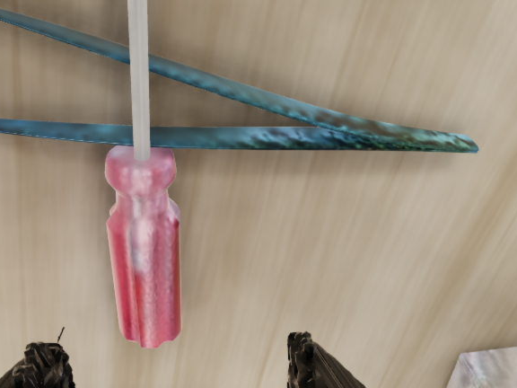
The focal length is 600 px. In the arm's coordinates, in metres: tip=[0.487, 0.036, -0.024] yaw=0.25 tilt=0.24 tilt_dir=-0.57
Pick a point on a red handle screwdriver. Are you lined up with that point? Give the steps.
Red handle screwdriver: at (146, 270)
Spot straight below the gripper: (155, 248)
Gap right in the picture ≈ -0.002 m
Gap up in the picture ≈ -0.006 m
Picture right, in the arm's axes = (cos(yaw), sin(yaw)) = (cos(0.25), sin(0.25)) = (0.969, 0.247)
Picture up, in the arm's axes = (-sin(yaw), cos(yaw)) = (-0.247, 0.969)
Move = gap right × picture right + gap up × picture up = -0.002 × (0.969, 0.247) + (-0.006) × (-0.247, 0.969) = (0.000, -0.006) m
New position = tip + move = (0.487, 0.036) + (0.000, -0.006) = (0.487, 0.030) m
Length of the move = √(0.000² + (-0.006)²) = 0.006 m
Lined up (within 0.02 m)? 0.006 < 0.02, so yes
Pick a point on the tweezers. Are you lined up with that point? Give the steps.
Tweezers: at (347, 136)
Spot straight below the gripper: (155, 248)
Gap right in the picture ≈ 0.042 m
Gap up in the picture ≈ 0.015 m
Picture right, in the arm's axes = (cos(yaw), sin(yaw)) = (cos(0.25), sin(0.25)) = (0.969, 0.247)
Picture up, in the arm's axes = (-sin(yaw), cos(yaw)) = (-0.247, 0.969)
Move = gap right × picture right + gap up × picture up = 0.042 × (0.969, 0.247) + 0.015 × (-0.247, 0.969) = (0.037, 0.025) m
New position = tip + move = (0.487, 0.036) + (0.037, 0.025) = (0.524, 0.061) m
Length of the move = √(0.037² + 0.025²) = 0.045 m
Lined up (within 0.02 m)? 0.045 ≥ 0.02, so no
